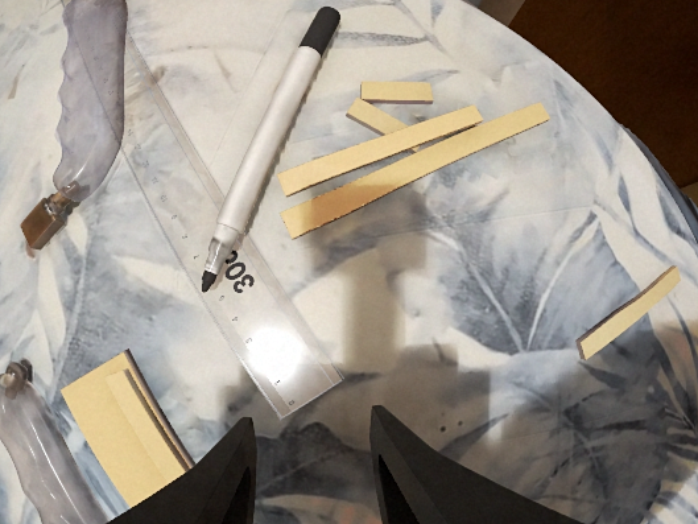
the depth at the translucent glass cutter at <99, 99>?
Approximately 130 mm
Which is more close to camera, the tan strip at <655, 294> or the marker pen at <228, 213>?
The marker pen
Find the depth of the clear ruler at <151, 159>.
Approximately 146 mm
Give the depth of the spot at pixel <238, 177> relative to the camera.
Approximately 138 mm
Is the spot at pixel <470, 522> or is the spot at pixel <487, 127> the farther one from the camera?
The spot at pixel <487, 127>
the depth at the spot at pixel <509, 114>?
Approximately 163 mm
Please verify whether the lens is less than 300 mm from the spot at pixel <147, 489>. (Y/N)
Y
